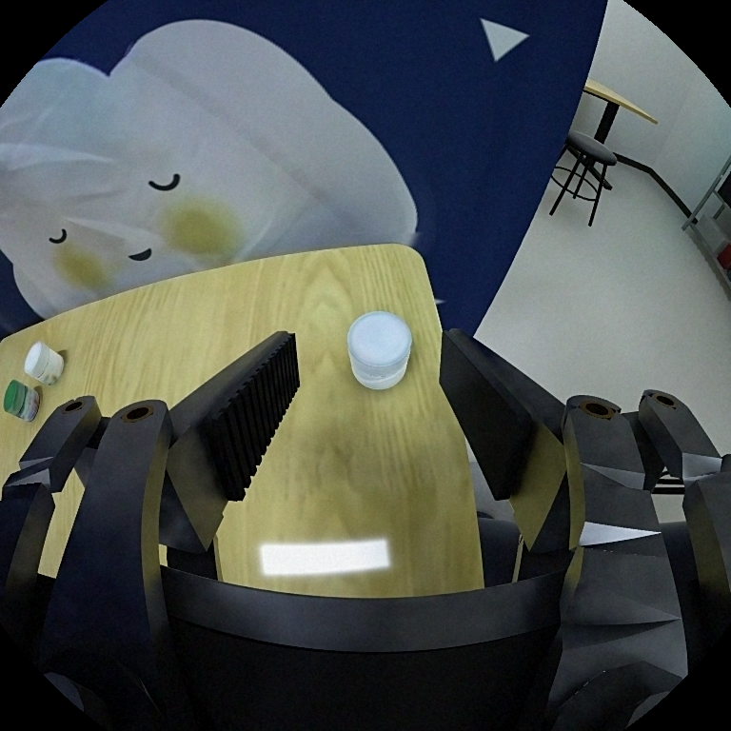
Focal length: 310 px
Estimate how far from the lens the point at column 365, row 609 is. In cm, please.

Approximately 1.9 cm.

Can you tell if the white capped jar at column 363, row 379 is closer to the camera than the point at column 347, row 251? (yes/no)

Yes.

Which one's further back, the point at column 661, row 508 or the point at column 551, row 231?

The point at column 551, row 231.

